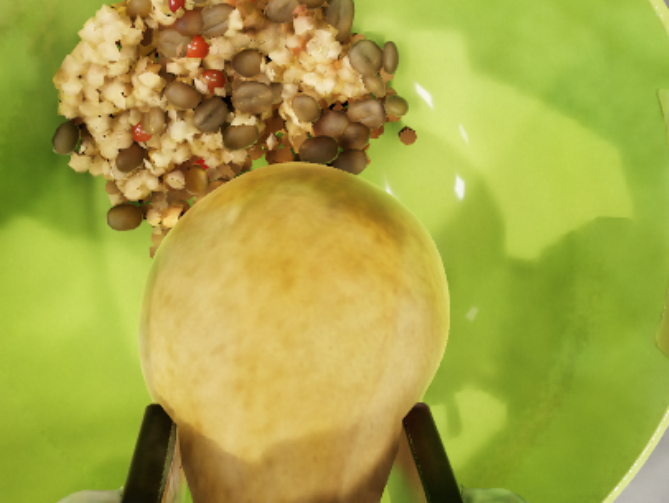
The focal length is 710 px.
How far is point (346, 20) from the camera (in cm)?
18.4
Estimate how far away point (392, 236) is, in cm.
13.9
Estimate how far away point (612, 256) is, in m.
0.168
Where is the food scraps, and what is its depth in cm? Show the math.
Pixel: (208, 108)
Endpoints: (62, 154), (357, 34)
Size in pixels = √((357 - 62)² + (154 - 34)²) = 318 px
Real size ≈ 8.7 cm
Depth = focal length × real size / size in pixels = 710 × 8.7 / 318 = 19.4 cm
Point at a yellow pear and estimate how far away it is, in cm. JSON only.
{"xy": [277, 263], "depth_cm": 12.9}
